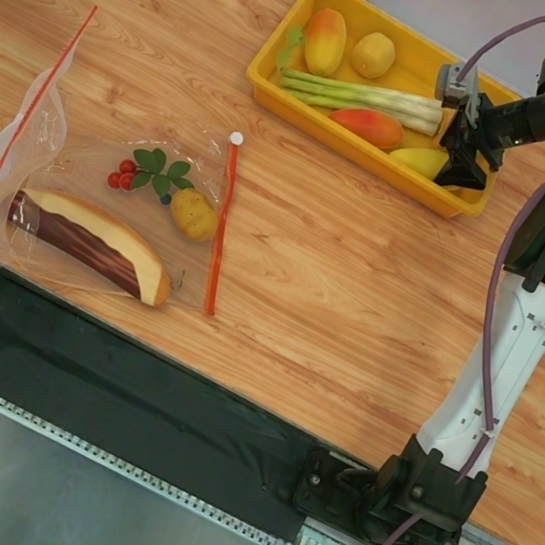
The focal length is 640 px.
**depth of the yellow fake food at (201, 221)
(in cm)**
78.5 cm

**How far does the yellow fake fruit at (367, 52) lie from the point of view of this shot? (in cm)**
97.2 cm

**I want to know how far point (445, 307) is from the camera. (in cm)**
88.9 cm

**What's the z-distance of point (287, 514) from the camera? (in cm)**
72.0 cm

